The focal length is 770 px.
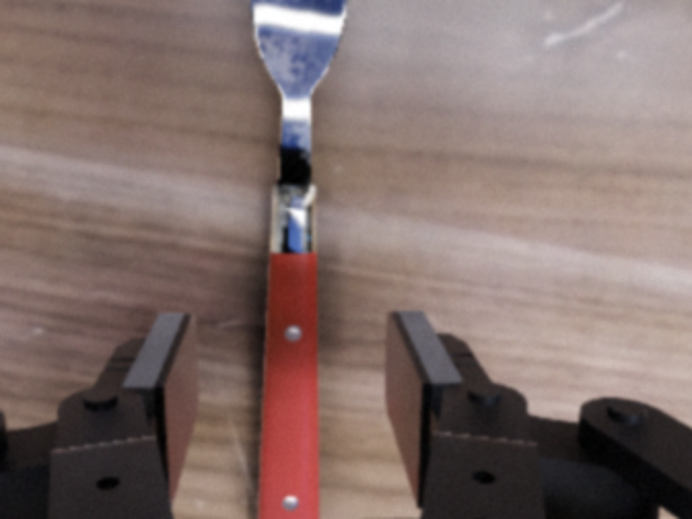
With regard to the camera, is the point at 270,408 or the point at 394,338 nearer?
the point at 394,338

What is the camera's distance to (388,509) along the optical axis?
226mm

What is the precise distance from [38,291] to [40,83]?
0.054 m

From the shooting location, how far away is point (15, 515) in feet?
0.339

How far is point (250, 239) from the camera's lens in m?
0.200

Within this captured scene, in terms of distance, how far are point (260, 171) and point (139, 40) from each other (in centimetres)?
4.4

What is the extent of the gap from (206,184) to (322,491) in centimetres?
9.4

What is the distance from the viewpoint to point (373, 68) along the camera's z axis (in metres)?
0.191

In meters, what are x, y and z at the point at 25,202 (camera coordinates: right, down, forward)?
(-0.083, -0.015, 0.192)

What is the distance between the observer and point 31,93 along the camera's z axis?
0.608ft

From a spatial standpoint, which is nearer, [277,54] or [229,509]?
[277,54]

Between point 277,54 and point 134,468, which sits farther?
point 277,54

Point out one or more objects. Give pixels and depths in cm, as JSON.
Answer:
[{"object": "red-handled fork", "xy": [307, 40], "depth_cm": 18.6}]

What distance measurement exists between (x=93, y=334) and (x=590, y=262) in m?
0.134

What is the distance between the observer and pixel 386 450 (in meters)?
0.220

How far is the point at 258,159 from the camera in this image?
19.5 centimetres

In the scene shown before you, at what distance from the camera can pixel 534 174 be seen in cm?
20.2

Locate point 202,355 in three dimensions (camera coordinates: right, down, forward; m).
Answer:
(-0.039, 0.026, 0.208)
